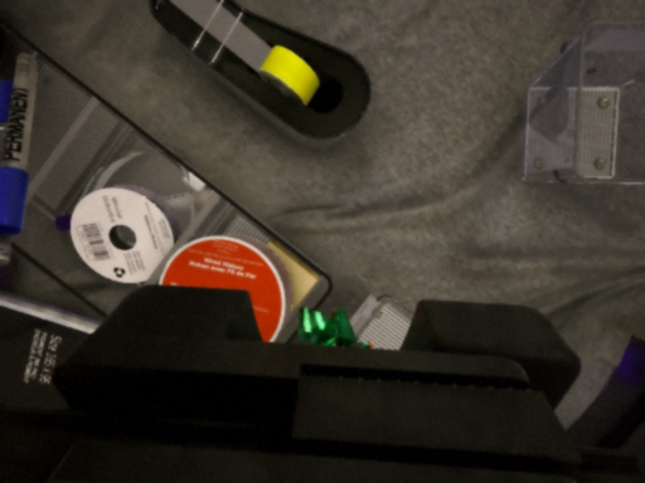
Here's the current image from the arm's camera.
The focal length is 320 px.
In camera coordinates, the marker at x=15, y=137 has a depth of 23.6cm.
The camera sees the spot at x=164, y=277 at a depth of 23.8cm.
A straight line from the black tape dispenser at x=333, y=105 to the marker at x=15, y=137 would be 24.2cm long.
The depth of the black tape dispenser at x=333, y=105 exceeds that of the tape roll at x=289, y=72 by 4.7cm.
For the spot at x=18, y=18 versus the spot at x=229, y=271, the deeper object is the spot at x=18, y=18.
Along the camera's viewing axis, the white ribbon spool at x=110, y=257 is 26.0cm out.
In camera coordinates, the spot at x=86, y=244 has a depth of 25.6cm.
